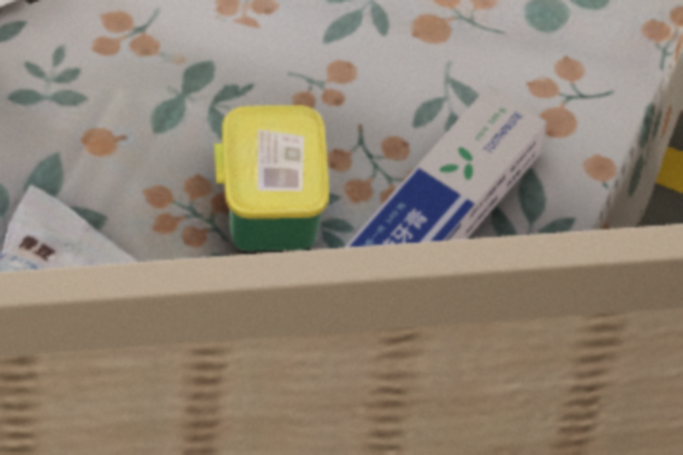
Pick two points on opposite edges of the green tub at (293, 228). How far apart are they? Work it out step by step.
Physical size ≈ 6.1 cm
Edge pixels: (231, 230), (317, 230)
Size in pixels = 317 - 231 = 86 px
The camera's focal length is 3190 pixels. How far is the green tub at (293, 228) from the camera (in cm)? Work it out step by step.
Depth = focal length × physical size / size in pixels = 3190 × 6.1 / 86 = 226.3 cm
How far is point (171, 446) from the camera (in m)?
1.188
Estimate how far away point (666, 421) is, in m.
1.202
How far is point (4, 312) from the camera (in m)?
1.086
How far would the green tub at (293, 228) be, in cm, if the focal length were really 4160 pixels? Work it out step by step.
Depth = focal length × physical size / size in pixels = 4160 × 6.1 / 86 = 295.1 cm
